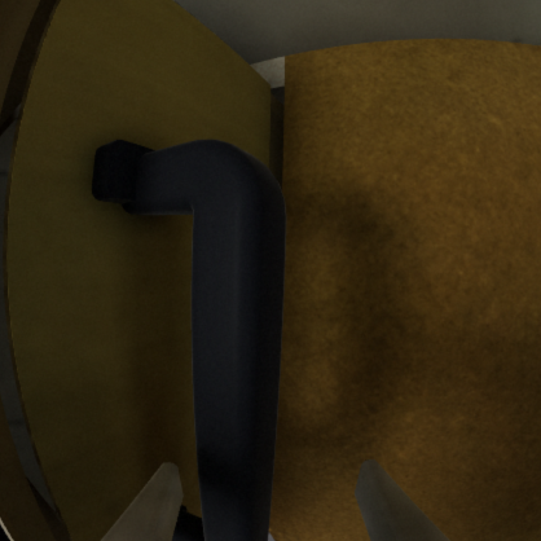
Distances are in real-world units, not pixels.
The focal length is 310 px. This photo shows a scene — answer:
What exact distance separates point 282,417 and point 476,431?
15.6 cm

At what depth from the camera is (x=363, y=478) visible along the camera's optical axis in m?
0.080

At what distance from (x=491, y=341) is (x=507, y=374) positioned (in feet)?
0.097

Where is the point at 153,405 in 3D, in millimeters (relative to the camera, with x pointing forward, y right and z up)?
(129, -54, -64)

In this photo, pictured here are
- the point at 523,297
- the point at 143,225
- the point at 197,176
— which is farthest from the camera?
the point at 523,297

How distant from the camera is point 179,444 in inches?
5.71

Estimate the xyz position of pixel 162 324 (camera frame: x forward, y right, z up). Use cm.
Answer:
(13.4, -4.9, -2.5)

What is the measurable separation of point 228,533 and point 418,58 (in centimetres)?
30.0

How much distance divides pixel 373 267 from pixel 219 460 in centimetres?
15.8

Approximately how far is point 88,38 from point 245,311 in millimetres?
117

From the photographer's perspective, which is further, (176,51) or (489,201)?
(489,201)

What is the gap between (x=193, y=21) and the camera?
0.424 ft

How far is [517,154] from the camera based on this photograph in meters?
0.152

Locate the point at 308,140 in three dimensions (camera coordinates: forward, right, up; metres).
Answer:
(0.218, 0.029, 0.098)

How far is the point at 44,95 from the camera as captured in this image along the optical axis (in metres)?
0.072

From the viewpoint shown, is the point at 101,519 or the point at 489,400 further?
the point at 489,400

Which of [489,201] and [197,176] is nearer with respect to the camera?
[197,176]

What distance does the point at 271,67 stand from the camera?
0.746 ft

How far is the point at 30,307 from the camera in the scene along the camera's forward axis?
0.078 meters

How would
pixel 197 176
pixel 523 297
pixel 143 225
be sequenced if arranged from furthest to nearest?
pixel 523 297 → pixel 143 225 → pixel 197 176

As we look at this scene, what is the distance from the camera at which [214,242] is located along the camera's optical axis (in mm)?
84

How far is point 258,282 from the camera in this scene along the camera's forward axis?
83mm

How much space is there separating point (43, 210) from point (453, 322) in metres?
0.225
